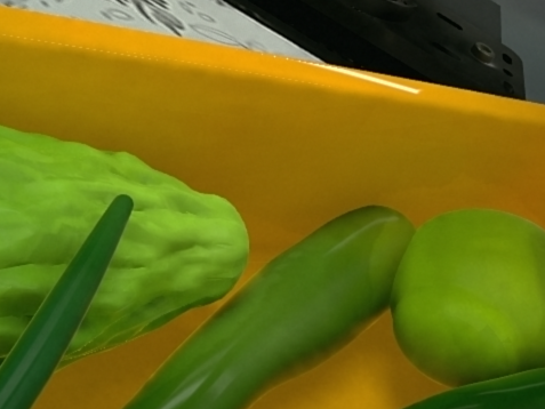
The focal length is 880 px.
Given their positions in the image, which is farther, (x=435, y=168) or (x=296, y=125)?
(x=435, y=168)

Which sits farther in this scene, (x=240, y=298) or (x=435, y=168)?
(x=435, y=168)

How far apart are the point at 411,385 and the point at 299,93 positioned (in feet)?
0.302

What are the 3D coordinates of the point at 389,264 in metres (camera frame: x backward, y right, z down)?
(-0.238, 0.032, 0.016)

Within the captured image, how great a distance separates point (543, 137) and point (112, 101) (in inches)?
5.86

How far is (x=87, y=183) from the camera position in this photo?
0.172 metres

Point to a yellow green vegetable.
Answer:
[502, 267]

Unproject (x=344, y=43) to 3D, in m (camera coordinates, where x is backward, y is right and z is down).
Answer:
(-0.408, 0.034, -0.075)

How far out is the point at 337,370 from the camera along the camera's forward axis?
239 mm

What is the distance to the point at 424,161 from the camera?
0.259 meters

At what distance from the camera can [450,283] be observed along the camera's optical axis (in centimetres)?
22.3

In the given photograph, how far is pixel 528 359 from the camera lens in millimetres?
222

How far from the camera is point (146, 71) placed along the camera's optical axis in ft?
0.621

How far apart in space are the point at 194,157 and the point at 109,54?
41 mm

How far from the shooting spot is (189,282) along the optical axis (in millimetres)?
189

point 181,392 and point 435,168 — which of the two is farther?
point 435,168

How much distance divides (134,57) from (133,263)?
0.143 feet

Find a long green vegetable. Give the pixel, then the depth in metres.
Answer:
(278, 318), 0.203 metres

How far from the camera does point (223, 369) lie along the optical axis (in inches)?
7.40
